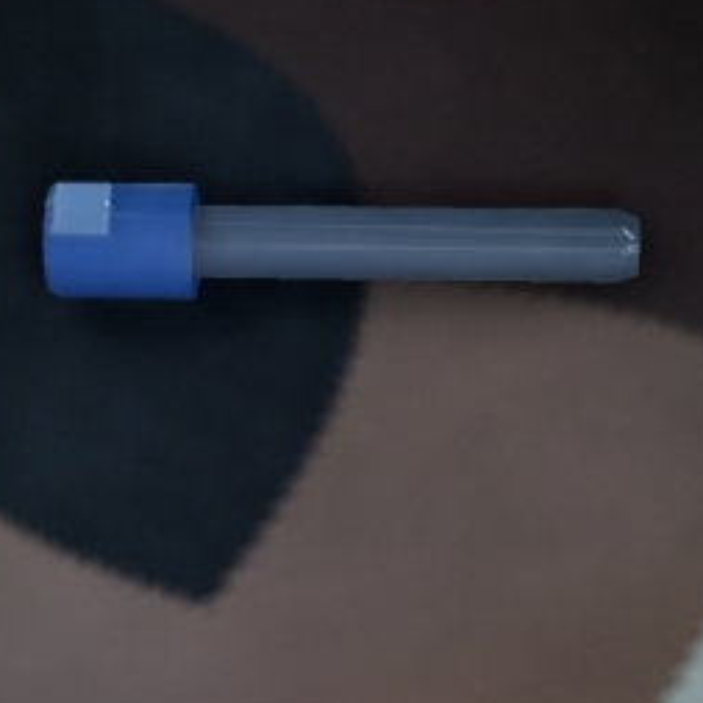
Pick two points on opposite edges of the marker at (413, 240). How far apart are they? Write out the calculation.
Real size ≈ 12.1 cm
Edges: (45, 240), (639, 240)
Apparent size = 639 - 45 = 594 px
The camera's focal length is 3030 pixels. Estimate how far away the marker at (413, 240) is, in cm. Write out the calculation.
Depth = focal length * real size / apparent size = 3030 * 12.1 / 594 = 61.7 cm
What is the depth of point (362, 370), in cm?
62.8
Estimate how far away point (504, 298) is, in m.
0.63
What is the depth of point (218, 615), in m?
0.61
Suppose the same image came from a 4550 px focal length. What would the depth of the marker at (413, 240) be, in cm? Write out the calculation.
Depth = focal length * real size / apparent size = 4550 * 12.1 / 594 = 92.7 cm
